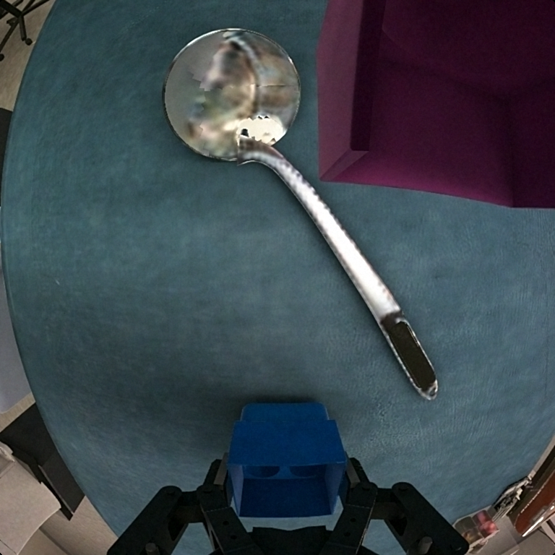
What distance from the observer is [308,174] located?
150 mm

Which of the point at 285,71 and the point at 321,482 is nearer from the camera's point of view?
the point at 285,71

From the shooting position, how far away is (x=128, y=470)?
202 mm

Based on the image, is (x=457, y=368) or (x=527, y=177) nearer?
(x=527, y=177)

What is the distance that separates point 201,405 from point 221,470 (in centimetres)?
6.5

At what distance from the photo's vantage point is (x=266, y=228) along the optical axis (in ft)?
0.51

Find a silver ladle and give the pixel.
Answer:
[241, 106]

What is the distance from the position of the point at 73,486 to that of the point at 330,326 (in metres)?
0.54

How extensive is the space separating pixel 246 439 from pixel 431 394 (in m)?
0.14

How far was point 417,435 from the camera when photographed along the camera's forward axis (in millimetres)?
188

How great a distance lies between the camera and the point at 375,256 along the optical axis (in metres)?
0.16

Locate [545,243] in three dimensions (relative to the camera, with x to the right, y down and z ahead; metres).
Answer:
(0.241, -0.030, 0.154)

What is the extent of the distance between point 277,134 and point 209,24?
108 millimetres

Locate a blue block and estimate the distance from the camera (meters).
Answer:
(273,456), 0.119 meters

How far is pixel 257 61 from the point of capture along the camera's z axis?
0.376 ft

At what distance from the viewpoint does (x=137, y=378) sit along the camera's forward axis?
17.8cm

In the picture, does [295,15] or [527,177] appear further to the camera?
[295,15]

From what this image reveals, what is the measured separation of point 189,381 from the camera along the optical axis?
0.18 m

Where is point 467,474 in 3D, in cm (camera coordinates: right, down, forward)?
(23.1, 23.9, 20.7)
